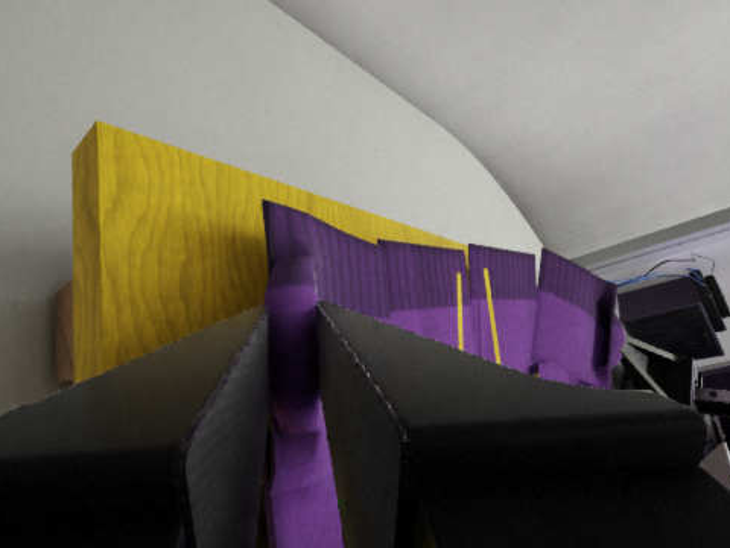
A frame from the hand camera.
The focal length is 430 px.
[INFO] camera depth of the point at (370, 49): 0.512 meters
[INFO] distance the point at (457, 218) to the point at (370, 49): 0.242 meters
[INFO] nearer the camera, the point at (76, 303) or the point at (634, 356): the point at (76, 303)
